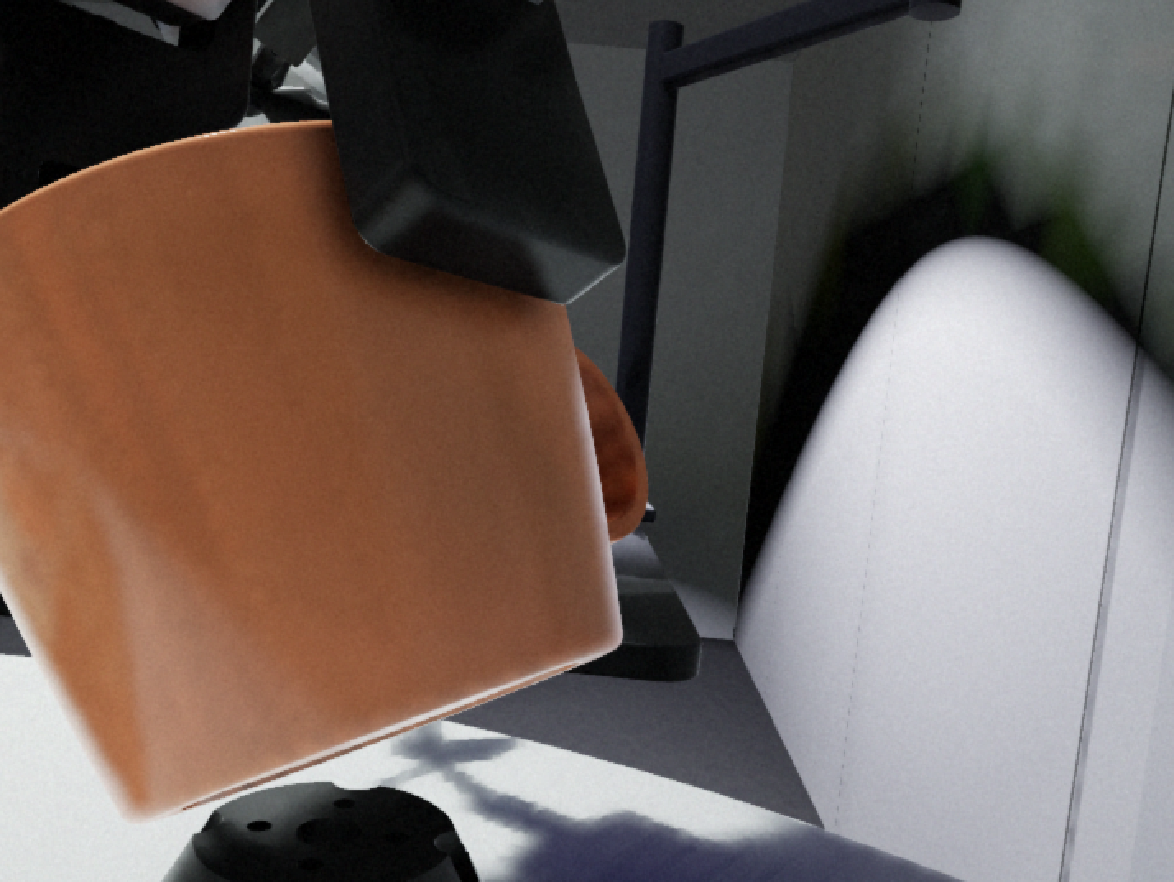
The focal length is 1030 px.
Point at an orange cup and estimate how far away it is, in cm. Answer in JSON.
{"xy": [372, 530], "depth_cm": 7.1}
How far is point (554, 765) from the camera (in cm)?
29.9
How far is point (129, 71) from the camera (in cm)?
12.9
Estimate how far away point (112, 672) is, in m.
0.072
